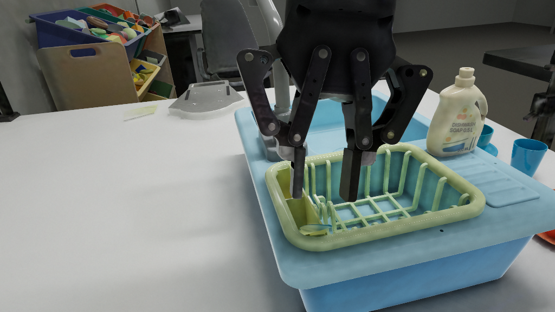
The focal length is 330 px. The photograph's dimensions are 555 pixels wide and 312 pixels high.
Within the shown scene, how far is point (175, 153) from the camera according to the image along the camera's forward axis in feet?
2.14

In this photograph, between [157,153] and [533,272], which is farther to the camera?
[157,153]

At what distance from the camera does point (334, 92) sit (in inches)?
8.81

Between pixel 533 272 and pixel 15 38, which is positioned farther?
pixel 15 38

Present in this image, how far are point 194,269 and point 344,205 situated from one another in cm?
19.2

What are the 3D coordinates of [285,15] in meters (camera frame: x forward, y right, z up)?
(0.221, 0.005, 0.095)

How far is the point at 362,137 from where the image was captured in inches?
8.95

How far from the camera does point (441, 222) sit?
0.892 feet

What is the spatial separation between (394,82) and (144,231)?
0.37 metres

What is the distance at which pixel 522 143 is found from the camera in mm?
501

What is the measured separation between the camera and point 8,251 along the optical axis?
0.43 m

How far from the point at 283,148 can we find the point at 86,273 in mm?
313

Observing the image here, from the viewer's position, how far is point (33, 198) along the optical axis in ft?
1.77

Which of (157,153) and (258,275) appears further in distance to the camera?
(157,153)

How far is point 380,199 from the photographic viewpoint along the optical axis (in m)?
0.40

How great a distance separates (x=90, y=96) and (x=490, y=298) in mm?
1360

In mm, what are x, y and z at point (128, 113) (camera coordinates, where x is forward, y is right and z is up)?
(874, -398, 113)
